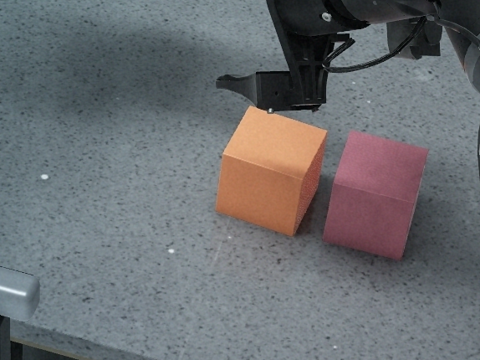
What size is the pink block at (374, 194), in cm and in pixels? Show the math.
True size ≈ 8.5 cm
Edges: (360, 250), (388, 139)
Size in the image = √((388 - 360)² + (250 - 139)²) = 114 px
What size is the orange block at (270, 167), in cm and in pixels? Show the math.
True size ≈ 8.2 cm
Edges: (253, 223), (287, 118)
Size in the image = √((287 - 253)² + (223 - 118)²) = 110 px
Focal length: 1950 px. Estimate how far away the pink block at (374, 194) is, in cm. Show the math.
Distance from the camera = focal length × true size / size in the image = 1950 × 8.5 / 114 = 145.4 cm
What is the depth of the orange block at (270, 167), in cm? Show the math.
Distance from the camera = focal length × true size / size in the image = 1950 × 8.2 / 110 = 145.4 cm
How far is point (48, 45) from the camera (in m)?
1.567
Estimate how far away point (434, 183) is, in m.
1.511
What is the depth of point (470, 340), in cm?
139.8
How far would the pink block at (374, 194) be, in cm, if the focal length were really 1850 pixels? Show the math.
Distance from the camera = focal length × true size / size in the image = 1850 × 8.5 / 114 = 137.9 cm
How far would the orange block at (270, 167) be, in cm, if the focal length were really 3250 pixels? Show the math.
Distance from the camera = focal length × true size / size in the image = 3250 × 8.2 / 110 = 242.3 cm
